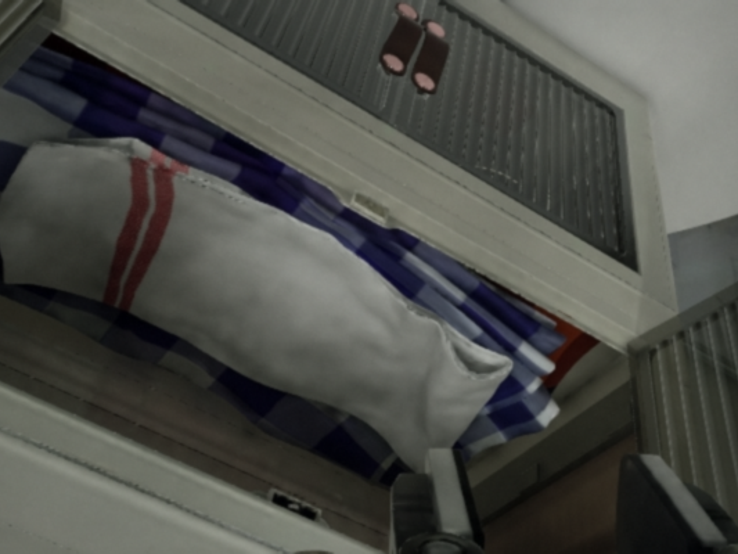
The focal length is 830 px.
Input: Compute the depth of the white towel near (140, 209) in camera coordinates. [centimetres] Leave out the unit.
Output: 50.8
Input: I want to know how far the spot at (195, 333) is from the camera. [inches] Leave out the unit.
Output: 22.9
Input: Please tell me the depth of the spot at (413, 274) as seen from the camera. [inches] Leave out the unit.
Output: 19.0
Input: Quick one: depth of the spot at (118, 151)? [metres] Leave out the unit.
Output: 0.443
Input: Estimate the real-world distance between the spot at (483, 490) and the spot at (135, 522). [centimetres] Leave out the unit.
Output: 42.2
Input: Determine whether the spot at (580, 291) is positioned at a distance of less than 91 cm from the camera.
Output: yes
